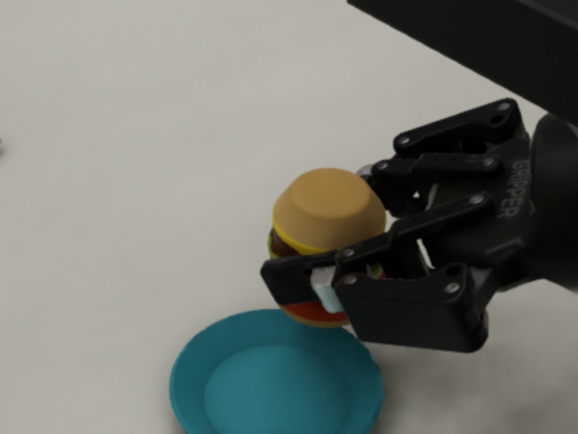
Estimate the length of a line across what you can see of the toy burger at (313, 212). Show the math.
Real size ≈ 4.7 cm
Edges: (272, 221), (379, 198)
Size in pixels = sqrt((379 - 272)^2 + (221 - 198)^2) = 109 px
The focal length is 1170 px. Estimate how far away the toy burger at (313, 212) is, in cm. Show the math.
Depth = focal length * real size / size in pixels = 1170 * 4.7 / 109 = 50.4 cm
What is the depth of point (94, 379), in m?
0.54
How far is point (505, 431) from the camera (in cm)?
52.8
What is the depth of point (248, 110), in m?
0.71
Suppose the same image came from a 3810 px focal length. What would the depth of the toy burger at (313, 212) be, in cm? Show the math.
Depth = focal length * real size / size in pixels = 3810 * 4.7 / 109 = 164.3 cm
